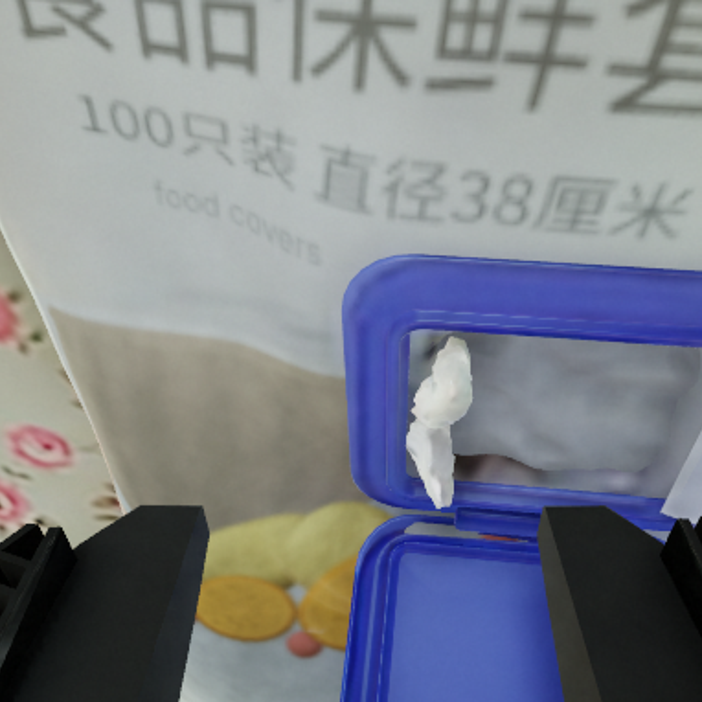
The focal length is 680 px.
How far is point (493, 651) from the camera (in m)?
0.131
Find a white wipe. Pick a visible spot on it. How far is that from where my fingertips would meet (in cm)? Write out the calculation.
Where the fingertips would meet: pixel (373, 496), depth ≈ 10.4 cm
White wipe: pixel (434, 425), depth ≈ 10.7 cm
Ahead = object depth - fingertip depth = 10.7 - 10.4 = 0.3 cm
Right of the fingertips ≈ 1.0 cm
Down from the fingertips ≈ -1.0 cm
Distance = sqrt(ahead^2 + right^2 + down^2) = sqrt(0.3^2 + 1.0^2 + (-1.0)^2) = 1.4 cm
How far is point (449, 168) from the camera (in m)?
0.088
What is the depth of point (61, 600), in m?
0.083
